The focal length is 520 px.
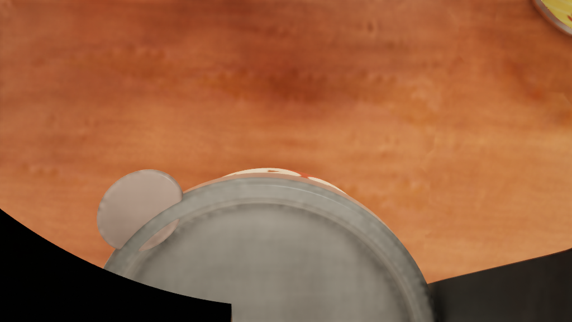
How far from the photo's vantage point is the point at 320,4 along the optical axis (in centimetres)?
16.1

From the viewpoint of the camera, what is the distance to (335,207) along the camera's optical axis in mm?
93

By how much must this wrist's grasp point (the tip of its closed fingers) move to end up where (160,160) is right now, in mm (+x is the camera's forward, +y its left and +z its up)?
(46, 34, 33)

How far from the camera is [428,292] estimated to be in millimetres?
95

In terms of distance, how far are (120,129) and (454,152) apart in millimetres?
105

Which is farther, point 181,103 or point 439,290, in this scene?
point 181,103

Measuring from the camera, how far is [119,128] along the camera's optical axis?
0.163m

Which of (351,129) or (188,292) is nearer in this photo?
(188,292)

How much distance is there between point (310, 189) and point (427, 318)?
32 mm

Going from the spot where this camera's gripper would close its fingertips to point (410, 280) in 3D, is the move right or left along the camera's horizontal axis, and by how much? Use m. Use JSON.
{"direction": "right", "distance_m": 0.028}

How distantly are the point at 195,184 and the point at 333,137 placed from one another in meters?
0.045

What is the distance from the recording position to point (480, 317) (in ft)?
0.258

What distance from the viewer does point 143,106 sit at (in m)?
0.162

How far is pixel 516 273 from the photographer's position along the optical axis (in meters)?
0.067

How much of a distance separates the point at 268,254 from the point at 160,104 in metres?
0.081

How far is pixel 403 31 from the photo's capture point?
0.162 meters

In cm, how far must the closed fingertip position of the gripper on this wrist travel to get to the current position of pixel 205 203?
3.6

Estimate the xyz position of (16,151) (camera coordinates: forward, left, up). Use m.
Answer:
(0.163, 0.084, 0.003)

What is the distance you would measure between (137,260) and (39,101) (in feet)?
0.293

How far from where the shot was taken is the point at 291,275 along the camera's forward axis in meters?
0.099

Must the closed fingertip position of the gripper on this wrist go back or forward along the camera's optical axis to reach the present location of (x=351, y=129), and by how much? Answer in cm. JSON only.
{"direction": "forward", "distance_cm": 4.6}

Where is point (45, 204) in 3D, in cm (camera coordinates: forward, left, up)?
(16.4, 7.5, -1.4)

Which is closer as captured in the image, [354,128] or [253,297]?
[253,297]

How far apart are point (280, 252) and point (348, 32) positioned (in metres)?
0.088

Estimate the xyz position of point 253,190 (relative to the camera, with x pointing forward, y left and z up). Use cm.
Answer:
(9.3, 0.6, -0.5)
